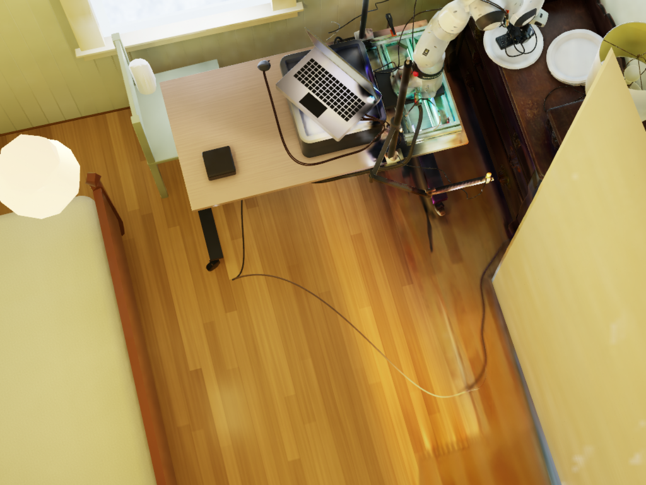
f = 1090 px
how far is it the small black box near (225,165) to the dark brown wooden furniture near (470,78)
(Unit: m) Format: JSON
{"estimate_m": 1.46}
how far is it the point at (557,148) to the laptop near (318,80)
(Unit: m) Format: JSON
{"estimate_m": 1.03}
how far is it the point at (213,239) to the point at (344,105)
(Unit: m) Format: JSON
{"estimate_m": 1.12}
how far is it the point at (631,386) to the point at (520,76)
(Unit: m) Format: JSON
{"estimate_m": 1.59}
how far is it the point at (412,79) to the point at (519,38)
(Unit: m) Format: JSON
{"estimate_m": 0.47}
